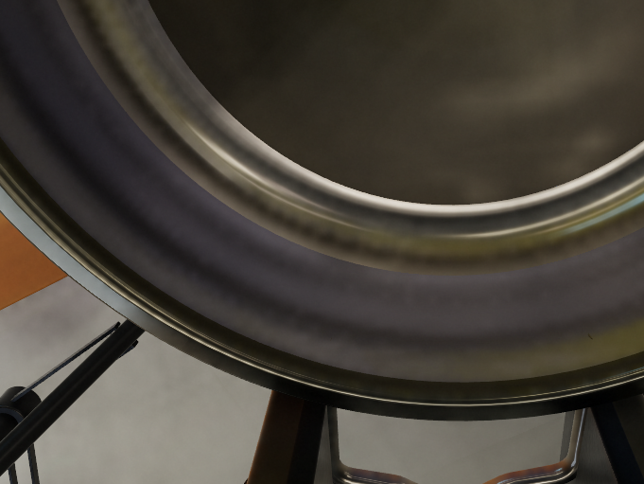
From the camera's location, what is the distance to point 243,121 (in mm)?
97

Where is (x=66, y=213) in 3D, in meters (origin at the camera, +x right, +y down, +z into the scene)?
(-0.024, -0.002, 0.074)

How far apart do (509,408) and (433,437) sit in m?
0.833

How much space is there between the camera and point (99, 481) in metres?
0.938

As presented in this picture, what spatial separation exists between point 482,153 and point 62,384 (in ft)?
1.933

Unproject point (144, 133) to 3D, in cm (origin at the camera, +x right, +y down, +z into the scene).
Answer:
(-2.1, -1.2, 9.2)

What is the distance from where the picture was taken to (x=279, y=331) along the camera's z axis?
82 millimetres

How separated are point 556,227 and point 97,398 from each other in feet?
2.832

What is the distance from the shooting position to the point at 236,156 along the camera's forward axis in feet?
0.323

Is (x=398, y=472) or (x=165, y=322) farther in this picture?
(x=398, y=472)

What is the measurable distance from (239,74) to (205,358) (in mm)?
36

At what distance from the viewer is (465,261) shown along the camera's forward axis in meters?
0.099

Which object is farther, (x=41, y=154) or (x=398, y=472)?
(x=398, y=472)

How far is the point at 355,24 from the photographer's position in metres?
0.091

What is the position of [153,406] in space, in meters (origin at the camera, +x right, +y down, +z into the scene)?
(-0.195, 0.194, 0.888)

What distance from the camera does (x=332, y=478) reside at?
92 millimetres

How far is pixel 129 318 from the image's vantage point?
0.250 feet

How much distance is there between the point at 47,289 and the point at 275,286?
0.806m

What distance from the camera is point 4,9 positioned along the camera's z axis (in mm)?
77

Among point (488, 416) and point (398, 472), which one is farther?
point (398, 472)

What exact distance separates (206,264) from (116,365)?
0.826 m
